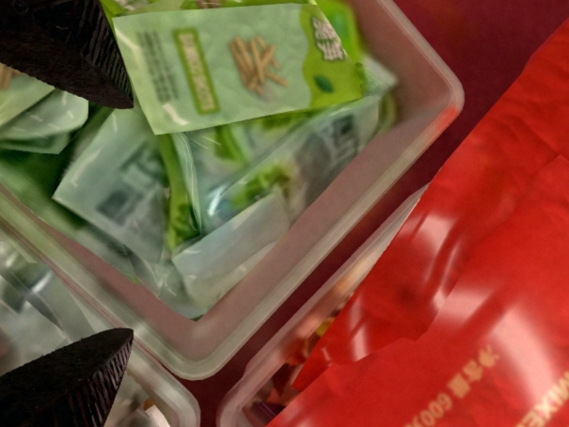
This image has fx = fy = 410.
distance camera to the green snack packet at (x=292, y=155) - 33.4cm.
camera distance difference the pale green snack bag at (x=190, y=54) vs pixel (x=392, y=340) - 4.6cm.
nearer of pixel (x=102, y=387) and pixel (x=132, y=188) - Pixel (x=102, y=387).
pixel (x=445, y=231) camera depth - 24.8cm.
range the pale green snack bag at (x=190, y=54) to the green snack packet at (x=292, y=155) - 10.4cm.
